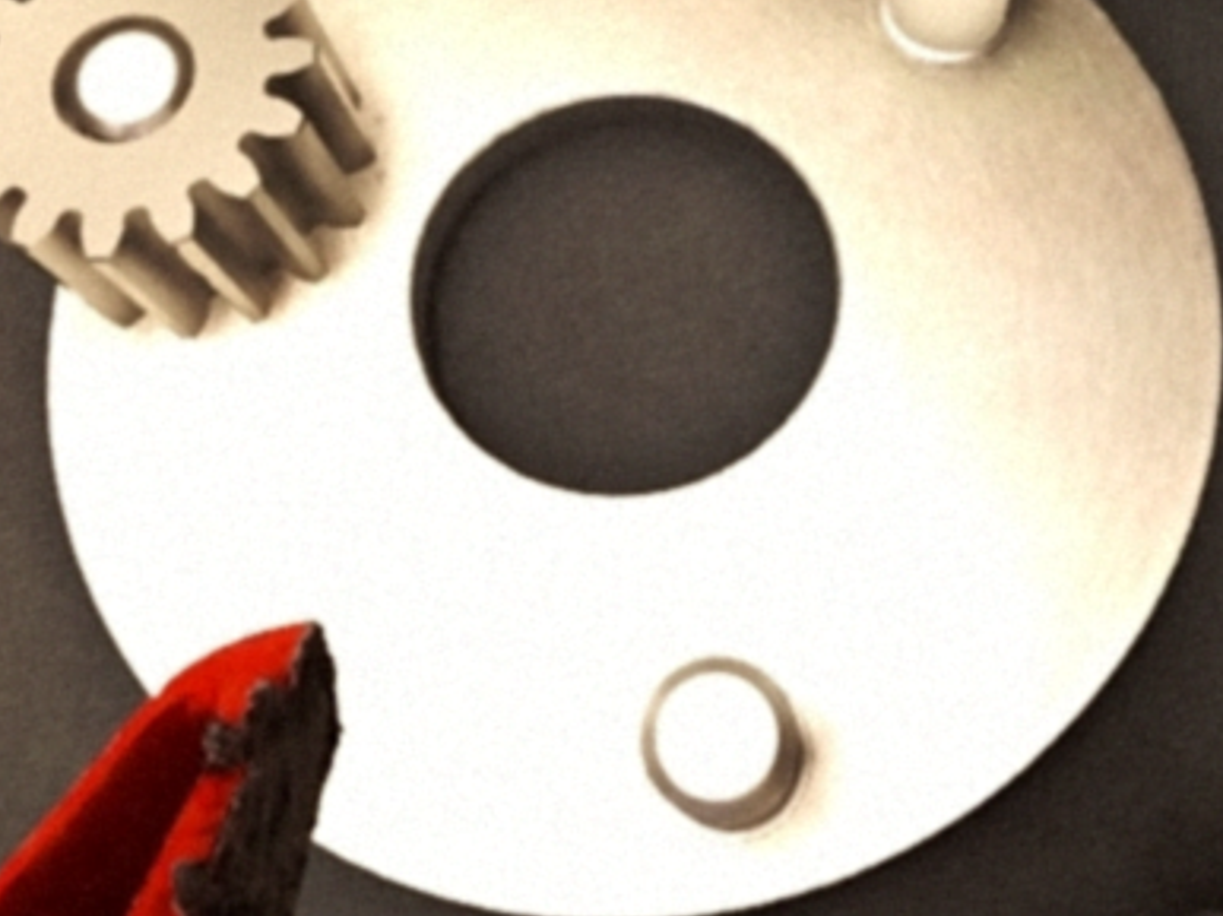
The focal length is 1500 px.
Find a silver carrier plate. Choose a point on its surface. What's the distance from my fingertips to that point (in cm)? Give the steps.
Where the fingertips would meet: at (839, 746), depth ~ 9.8 cm
Silver carrier plate: at (974, 318), depth ~ 17.2 cm
Forward = object depth - fingertip depth = 17.2 - 9.8 = 7.4 cm
Right of the fingertips ~ 2.3 cm
Down from the fingertips ~ -2.5 cm
Straight-line distance = sqrt(forward**2 + right**2 + down**2) = sqrt(7.4**2 + 2.3**2 + (-2.5)**2) = 8.1 cm
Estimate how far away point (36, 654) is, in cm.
17.3
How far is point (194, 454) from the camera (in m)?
0.172
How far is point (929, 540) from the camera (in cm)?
16.3
